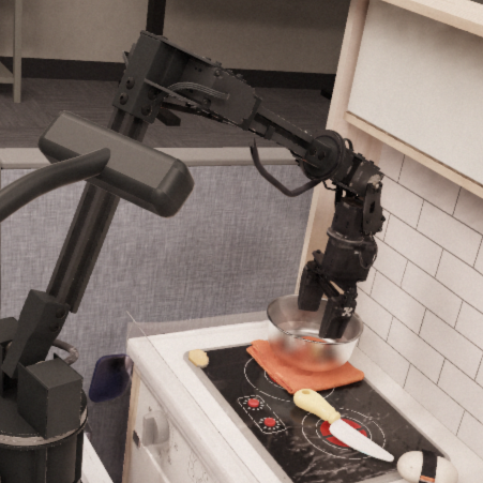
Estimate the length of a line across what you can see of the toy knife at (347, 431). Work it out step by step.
Physical size ≈ 12.2 cm
Endpoints: (297, 390), (380, 459)
Size in pixels = √((380 - 297)² + (459 - 390)²) = 108 px
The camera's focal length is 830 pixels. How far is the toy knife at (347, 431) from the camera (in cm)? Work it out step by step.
Distance = focal length × physical size / size in pixels = 830 × 12.2 / 108 = 93.8 cm
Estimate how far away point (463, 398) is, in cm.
91.9
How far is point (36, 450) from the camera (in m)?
0.646
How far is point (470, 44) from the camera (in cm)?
76.3
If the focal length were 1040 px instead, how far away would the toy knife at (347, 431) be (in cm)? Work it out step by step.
Distance = focal length × physical size / size in pixels = 1040 × 12.2 / 108 = 117.5 cm
